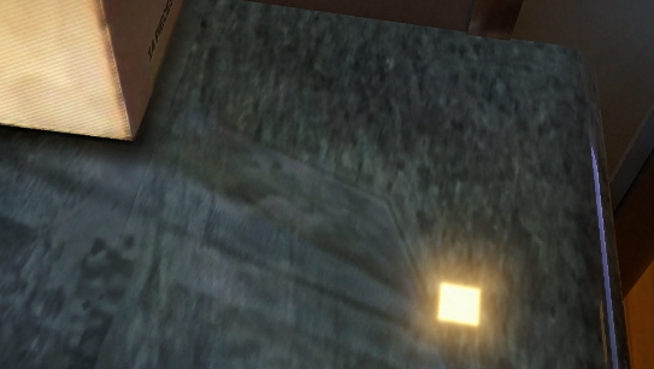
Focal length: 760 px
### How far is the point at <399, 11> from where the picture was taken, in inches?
14.7 inches

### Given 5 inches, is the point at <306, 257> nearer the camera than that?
no

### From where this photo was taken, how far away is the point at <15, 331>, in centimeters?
26.5 centimeters

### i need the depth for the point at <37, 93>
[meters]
0.296 meters

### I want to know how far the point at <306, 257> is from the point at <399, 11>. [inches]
5.8 inches

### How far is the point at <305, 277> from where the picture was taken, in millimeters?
285 millimeters

